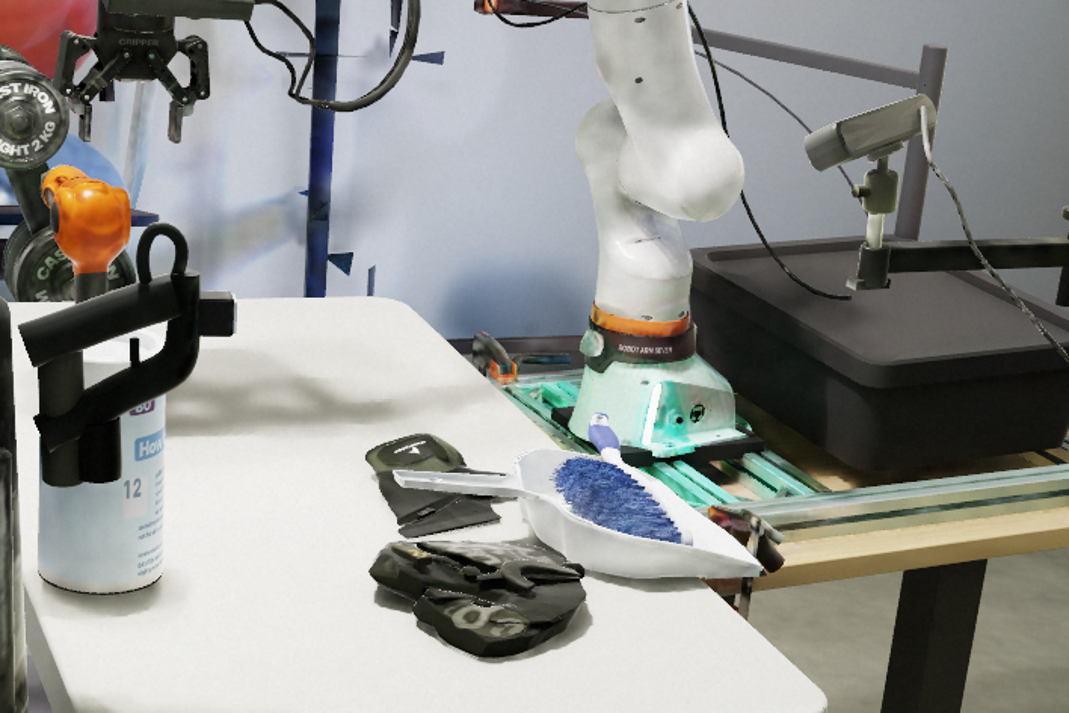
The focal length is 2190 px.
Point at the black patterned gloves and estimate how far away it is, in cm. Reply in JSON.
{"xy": [511, 582], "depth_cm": 188.7}
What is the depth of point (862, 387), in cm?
257.6
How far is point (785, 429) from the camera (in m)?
2.857
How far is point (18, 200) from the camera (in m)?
2.933
